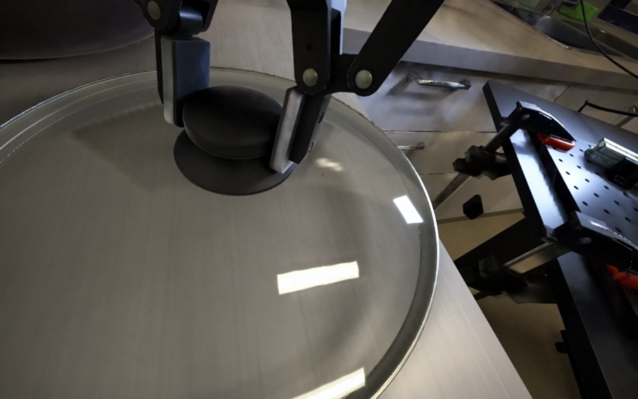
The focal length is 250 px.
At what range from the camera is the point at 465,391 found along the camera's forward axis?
0.13 metres

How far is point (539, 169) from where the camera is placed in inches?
12.63

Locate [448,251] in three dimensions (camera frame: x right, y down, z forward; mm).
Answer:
(713, 286, 1359)

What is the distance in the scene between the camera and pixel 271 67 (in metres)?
0.28

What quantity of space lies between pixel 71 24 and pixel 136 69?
0.153ft

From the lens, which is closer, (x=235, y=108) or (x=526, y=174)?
(x=235, y=108)

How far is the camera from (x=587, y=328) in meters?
0.19

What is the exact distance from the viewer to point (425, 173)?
907 millimetres

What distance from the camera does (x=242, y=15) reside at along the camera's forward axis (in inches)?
13.37

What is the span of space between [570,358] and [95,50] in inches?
69.78

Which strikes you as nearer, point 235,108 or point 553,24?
point 235,108

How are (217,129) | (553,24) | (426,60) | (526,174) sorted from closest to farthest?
(217,129) → (526,174) → (426,60) → (553,24)

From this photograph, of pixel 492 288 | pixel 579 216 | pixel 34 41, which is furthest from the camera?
pixel 492 288

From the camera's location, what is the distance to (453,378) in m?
0.13

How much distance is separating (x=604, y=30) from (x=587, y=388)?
178.3cm

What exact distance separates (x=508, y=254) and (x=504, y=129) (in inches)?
7.45

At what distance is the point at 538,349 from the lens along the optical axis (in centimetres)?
113.8

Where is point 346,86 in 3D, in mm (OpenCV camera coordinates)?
(10, -40, 89)

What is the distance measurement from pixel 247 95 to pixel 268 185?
0.04 m

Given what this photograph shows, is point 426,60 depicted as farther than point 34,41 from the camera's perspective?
Yes

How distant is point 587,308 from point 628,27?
1.939 feet

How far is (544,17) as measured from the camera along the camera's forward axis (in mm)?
1032

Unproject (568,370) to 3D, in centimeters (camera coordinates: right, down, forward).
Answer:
(112.1, 76.6, 111.2)
